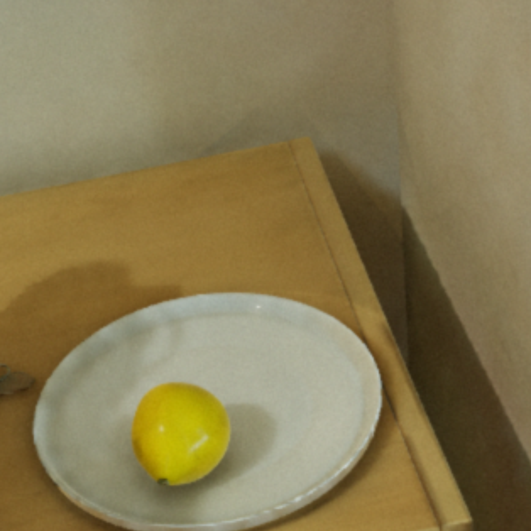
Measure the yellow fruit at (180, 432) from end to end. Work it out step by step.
Physical size ~ 7.1 cm
Opposite edges: (180, 382), (180, 483)
Apparent size = 483 - 382 = 101 px
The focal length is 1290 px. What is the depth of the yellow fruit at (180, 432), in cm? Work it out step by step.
Distance = focal length * physical size / apparent size = 1290 * 7.1 / 101 = 90.7 cm
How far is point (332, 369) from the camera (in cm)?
101.3
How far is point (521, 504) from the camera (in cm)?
112.6
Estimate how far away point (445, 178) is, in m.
1.176
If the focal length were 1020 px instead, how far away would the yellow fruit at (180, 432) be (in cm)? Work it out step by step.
Distance = focal length * physical size / apparent size = 1020 * 7.1 / 101 = 71.7 cm
